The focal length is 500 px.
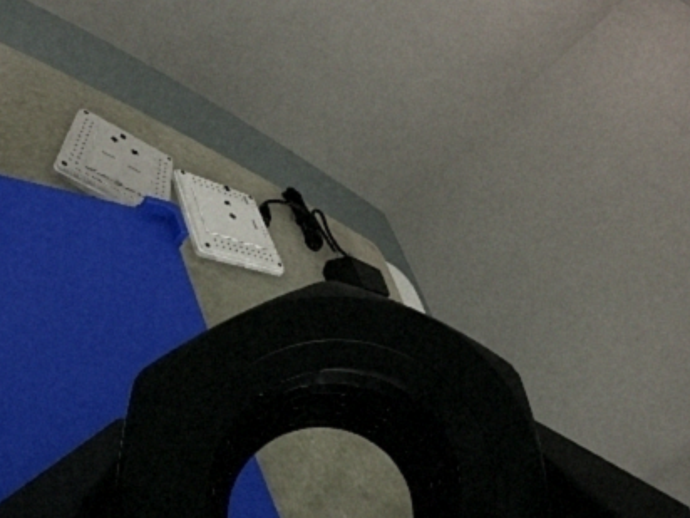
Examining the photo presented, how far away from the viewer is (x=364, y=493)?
300 mm

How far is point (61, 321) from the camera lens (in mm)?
146

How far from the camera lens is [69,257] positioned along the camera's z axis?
16.6cm

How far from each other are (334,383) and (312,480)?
9.25 inches

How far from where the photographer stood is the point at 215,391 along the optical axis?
59 mm

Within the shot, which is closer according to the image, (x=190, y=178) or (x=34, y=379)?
(x=34, y=379)

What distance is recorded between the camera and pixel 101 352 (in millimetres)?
151

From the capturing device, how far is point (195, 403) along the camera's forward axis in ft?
0.19

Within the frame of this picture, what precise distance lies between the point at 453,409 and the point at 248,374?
27mm

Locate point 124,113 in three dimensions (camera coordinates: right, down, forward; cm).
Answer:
(-17.9, -12.4, 37.8)

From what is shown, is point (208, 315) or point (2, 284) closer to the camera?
point (2, 284)

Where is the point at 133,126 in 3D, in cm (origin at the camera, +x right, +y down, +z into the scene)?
(-16.9, -11.0, 37.4)

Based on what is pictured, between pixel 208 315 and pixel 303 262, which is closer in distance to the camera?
pixel 208 315

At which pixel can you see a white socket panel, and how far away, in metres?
(242, 230), 0.378 metres

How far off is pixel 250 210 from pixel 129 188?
12.1 centimetres

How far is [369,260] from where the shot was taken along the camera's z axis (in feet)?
1.85

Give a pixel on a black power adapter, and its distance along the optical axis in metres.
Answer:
(355, 272), 0.431 metres

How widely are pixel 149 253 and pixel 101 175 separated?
4.99 inches

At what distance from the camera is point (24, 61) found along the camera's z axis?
316 mm
